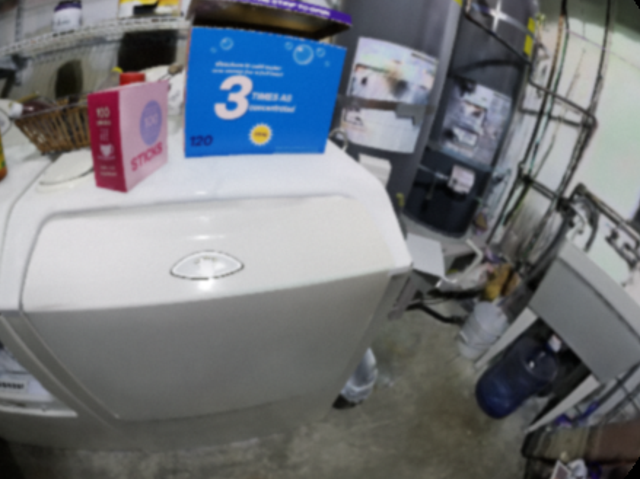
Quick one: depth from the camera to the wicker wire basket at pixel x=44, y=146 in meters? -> around 0.345 metres
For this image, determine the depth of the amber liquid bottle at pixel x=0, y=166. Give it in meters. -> around 0.262 metres
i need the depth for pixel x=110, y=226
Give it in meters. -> around 0.295 metres
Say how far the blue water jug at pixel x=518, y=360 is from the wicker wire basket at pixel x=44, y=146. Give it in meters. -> around 1.674 metres
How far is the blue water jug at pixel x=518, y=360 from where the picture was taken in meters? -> around 0.892 metres
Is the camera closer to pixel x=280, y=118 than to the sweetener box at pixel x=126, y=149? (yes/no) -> no
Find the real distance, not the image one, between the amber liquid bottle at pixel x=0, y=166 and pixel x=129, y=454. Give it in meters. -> around 0.985 metres
